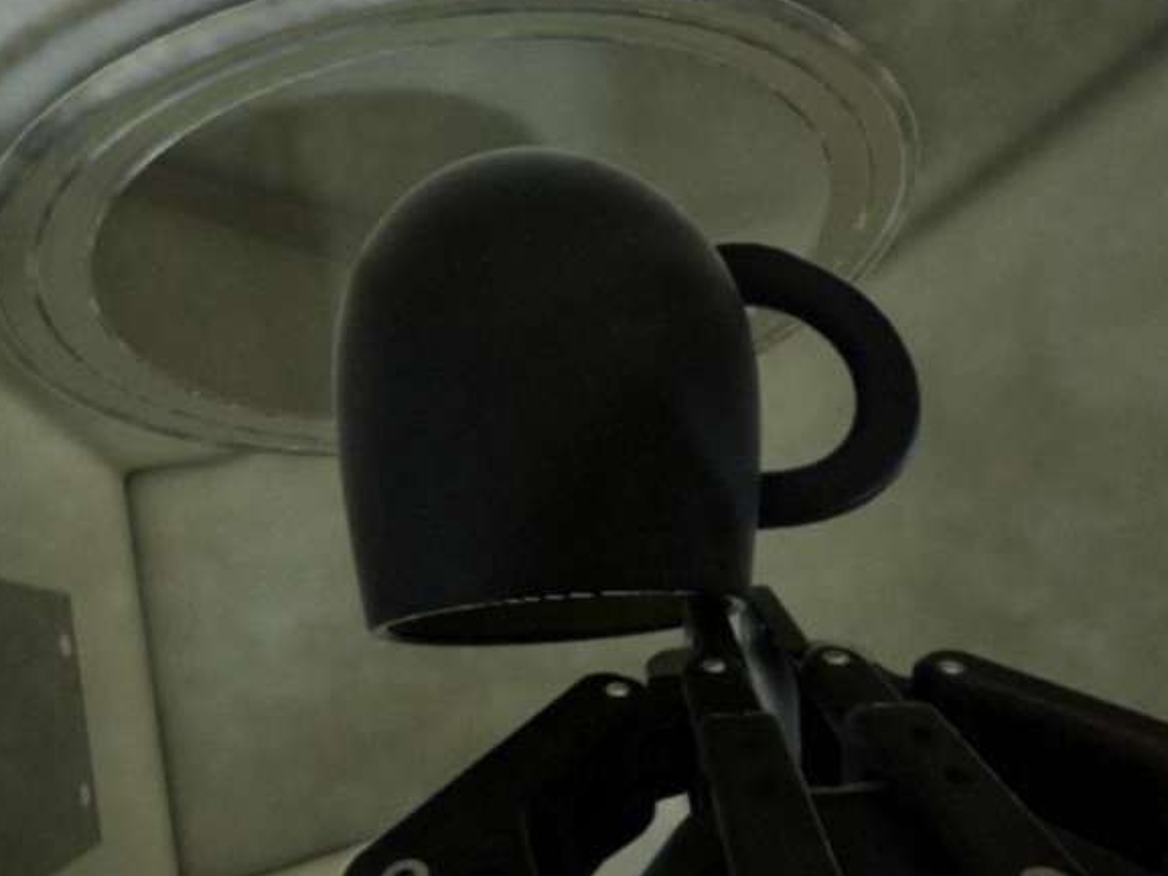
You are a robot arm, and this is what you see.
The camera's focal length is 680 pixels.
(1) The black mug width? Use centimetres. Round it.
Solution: 13 cm.
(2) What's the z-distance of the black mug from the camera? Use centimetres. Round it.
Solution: 12 cm.
